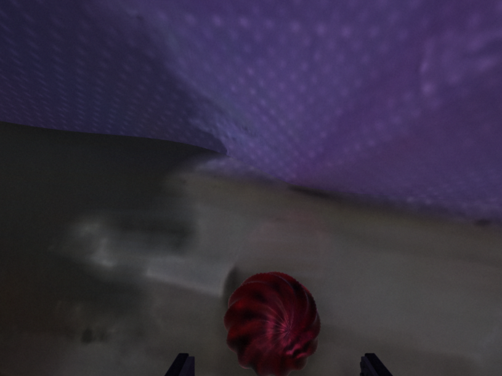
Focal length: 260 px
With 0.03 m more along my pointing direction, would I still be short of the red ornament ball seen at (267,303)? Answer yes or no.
no
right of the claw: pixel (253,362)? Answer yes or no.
no
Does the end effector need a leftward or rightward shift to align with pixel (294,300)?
right
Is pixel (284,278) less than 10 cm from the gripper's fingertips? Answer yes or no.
yes
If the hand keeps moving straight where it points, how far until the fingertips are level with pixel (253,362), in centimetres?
approx. 1.1 cm
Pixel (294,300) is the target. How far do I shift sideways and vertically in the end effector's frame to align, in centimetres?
right by 1.2 cm; up by 2.2 cm
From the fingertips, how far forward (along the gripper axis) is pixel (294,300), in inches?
approx. 0.7 in
